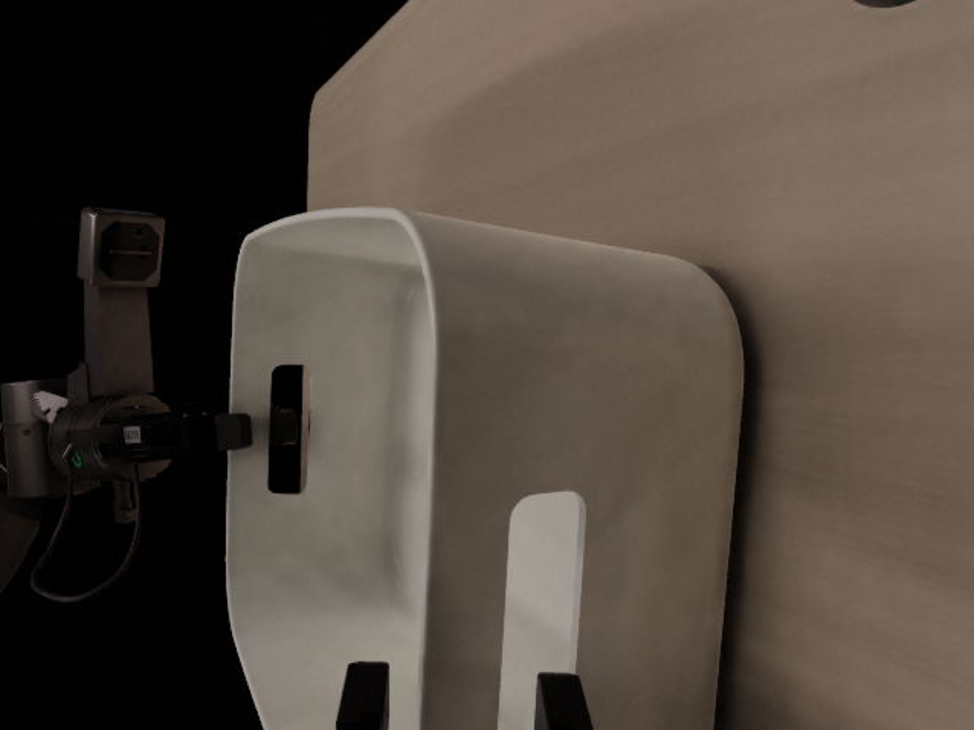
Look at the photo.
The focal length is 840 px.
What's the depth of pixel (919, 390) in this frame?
7.0 inches
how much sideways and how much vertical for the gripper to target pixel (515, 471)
Right: 0.5 inches / up: 1.5 inches
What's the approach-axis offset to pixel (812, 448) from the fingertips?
1.7 inches
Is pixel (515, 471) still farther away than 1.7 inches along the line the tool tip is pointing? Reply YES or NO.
NO
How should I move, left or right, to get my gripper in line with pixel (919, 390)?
Right
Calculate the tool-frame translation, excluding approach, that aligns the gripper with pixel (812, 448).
Right: 3.4 inches / up: 1.5 inches
